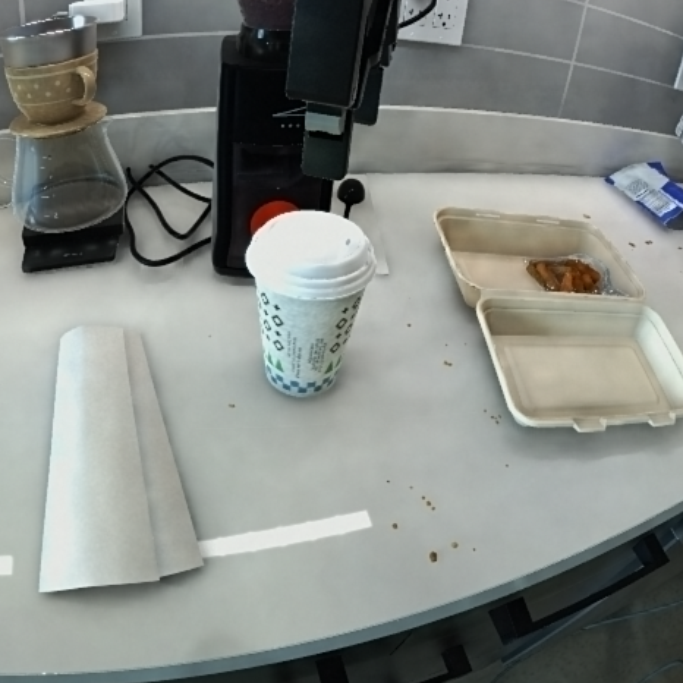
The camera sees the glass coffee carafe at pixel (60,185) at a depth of 0.476 m.
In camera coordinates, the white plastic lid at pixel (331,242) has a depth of 0.360 m.
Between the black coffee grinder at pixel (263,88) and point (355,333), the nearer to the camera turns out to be the black coffee grinder at pixel (263,88).
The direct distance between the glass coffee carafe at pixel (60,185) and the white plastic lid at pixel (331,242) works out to 0.317 m.
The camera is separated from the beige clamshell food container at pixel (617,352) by 0.505 m.
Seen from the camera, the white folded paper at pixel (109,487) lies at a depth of 0.322 m.
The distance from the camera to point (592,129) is 0.825 m.
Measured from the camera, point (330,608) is 0.304 m away.
